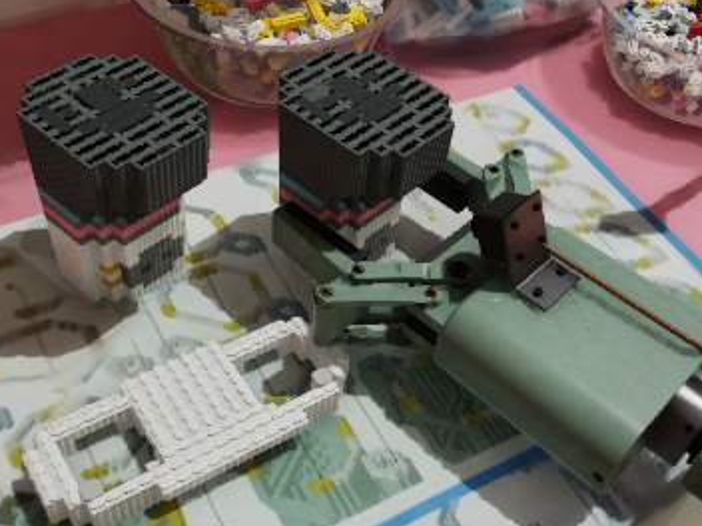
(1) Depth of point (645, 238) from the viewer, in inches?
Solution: 20.1 in.
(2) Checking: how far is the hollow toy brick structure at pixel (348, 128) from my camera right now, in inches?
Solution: 15.6 in.
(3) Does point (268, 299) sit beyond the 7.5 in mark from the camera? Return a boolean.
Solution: True
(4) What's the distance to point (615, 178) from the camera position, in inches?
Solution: 21.4 in.
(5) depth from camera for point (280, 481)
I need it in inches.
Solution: 15.3 in.
